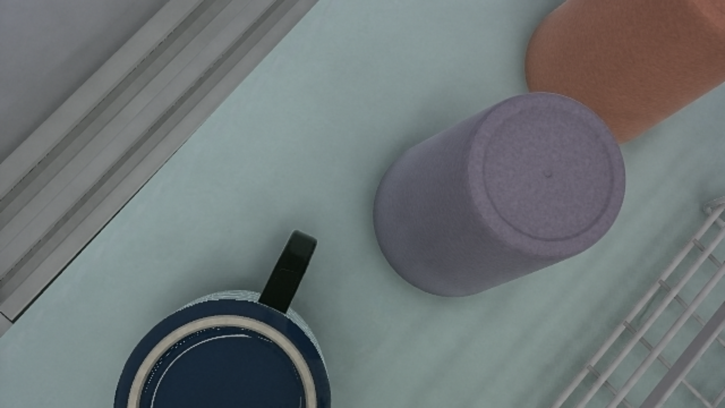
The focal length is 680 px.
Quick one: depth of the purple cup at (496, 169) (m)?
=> 0.239
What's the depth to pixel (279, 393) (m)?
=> 0.259
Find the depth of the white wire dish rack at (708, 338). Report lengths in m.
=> 0.254
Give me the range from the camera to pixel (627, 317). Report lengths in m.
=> 0.356
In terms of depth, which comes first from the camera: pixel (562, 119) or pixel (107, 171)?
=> pixel (562, 119)
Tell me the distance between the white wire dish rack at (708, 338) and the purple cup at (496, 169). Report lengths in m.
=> 0.105
